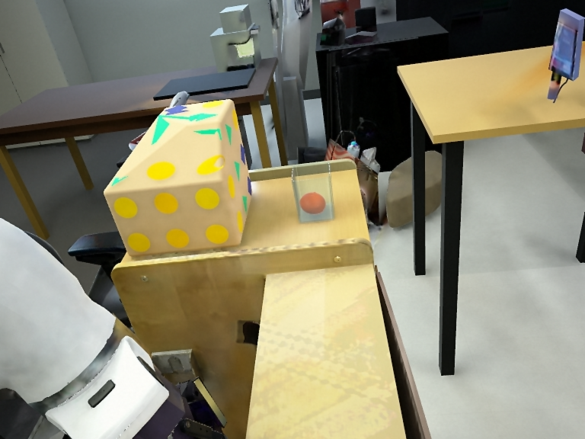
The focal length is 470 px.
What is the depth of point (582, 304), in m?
1.851
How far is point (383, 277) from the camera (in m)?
2.168
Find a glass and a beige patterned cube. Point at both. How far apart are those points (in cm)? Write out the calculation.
Glass: pixel (314, 206), depth ≈ 72.8 cm
Beige patterned cube: pixel (177, 183), depth ≈ 66.2 cm
Difference across the image ≈ 19.8 cm
Depth difference = 72.8 - 66.2 = 6.6 cm
Distance = sqrt(difference across the image^2 + depth difference^2) = sqrt(19.8^2 + 6.6^2) = 20.9 cm
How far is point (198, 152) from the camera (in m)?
0.669
